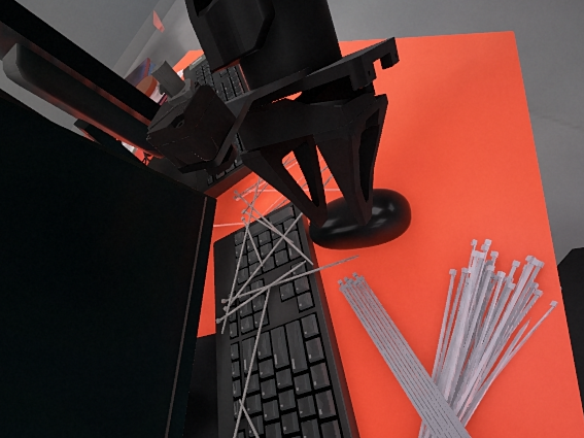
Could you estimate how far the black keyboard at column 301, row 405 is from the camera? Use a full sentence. The distance from the camera to the black keyboard at column 301, row 405 is 0.295 m.
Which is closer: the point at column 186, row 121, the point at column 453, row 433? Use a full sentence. Of the point at column 186, row 121 and the point at column 453, row 433, the one in front from the camera's view is the point at column 186, row 121.
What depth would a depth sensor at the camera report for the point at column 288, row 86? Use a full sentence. The point at column 288, row 86 sits 0.171 m from the camera.
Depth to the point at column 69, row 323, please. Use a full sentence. Relative to the camera, the point at column 69, row 323 sits at a depth of 0.257 m.
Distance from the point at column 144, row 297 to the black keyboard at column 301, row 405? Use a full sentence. Going straight from the black keyboard at column 301, row 405 to the point at column 144, row 297 covers 0.173 m.
